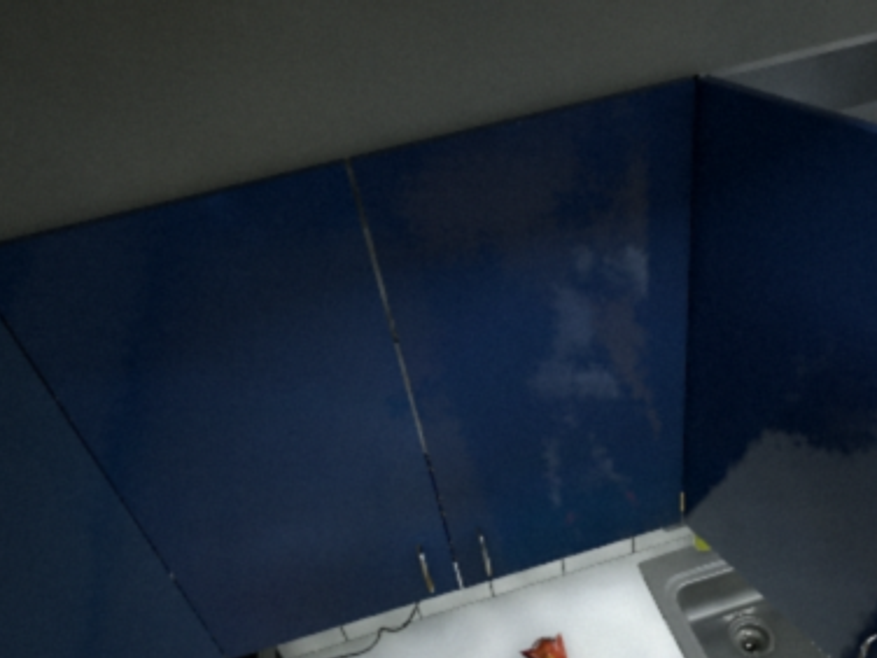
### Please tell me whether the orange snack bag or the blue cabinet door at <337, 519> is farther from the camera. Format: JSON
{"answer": "orange snack bag"}

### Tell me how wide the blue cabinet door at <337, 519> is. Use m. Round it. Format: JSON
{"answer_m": 0.4}

